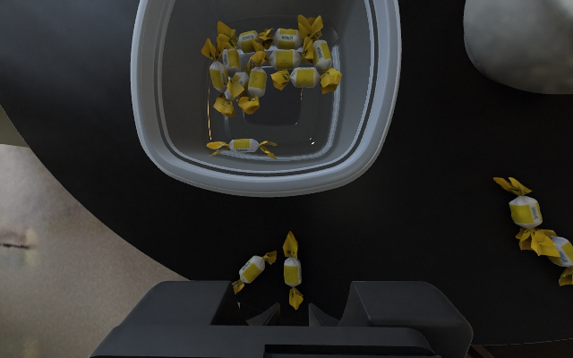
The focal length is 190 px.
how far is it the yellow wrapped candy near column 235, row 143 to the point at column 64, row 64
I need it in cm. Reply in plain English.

It's about 21.4 centimeters.

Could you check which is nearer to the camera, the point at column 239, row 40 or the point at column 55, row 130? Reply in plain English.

The point at column 239, row 40.

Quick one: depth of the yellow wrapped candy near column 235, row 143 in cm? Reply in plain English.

It's about 16.5 centimeters away.

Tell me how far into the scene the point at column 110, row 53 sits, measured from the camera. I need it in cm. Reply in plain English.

Roughly 19.6 centimeters from the viewpoint.

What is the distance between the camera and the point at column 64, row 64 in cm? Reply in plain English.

About 20.1 centimeters.

